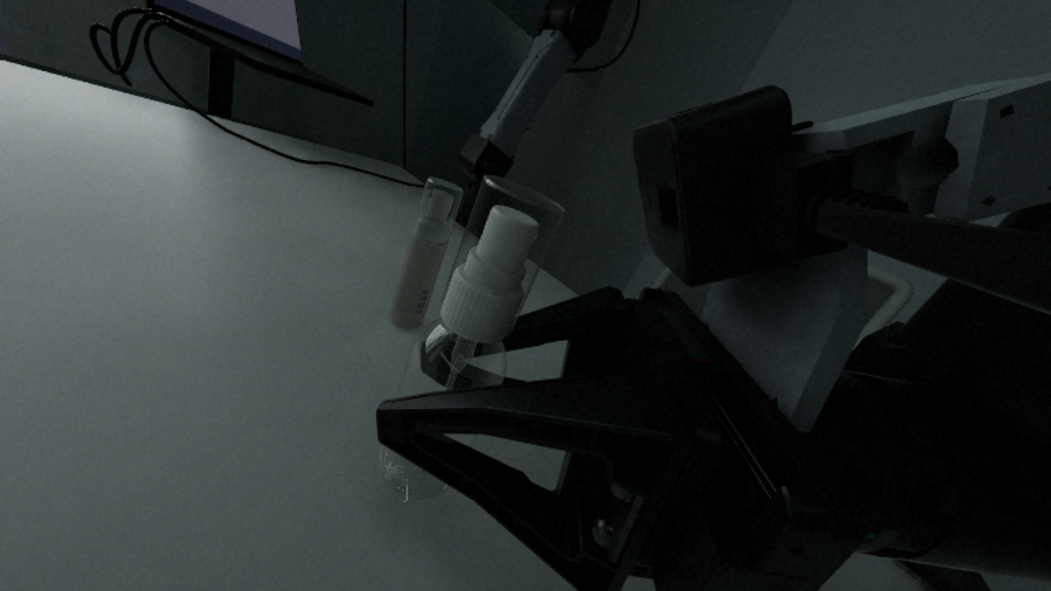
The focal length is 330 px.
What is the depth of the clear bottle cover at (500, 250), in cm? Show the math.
Real size ≈ 4.3 cm
Endpoints: (467, 336), (526, 187)
Size in pixels = √((526 − 467)² + (336 − 187)²) = 160 px
Distance from the camera = focal length × real size / size in pixels = 330 × 4.3 / 160 = 8.9 cm
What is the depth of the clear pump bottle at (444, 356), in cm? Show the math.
Real size ≈ 3.0 cm
Endpoints: (408, 358), (506, 353)
Size in pixels = √((506 − 408)² + (358 − 353)²) = 98 px
Distance from the camera = focal length × real size / size in pixels = 330 × 3.0 / 98 = 10.1 cm
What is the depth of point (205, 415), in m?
0.165
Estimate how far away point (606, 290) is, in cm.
13.2
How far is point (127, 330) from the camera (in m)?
0.187
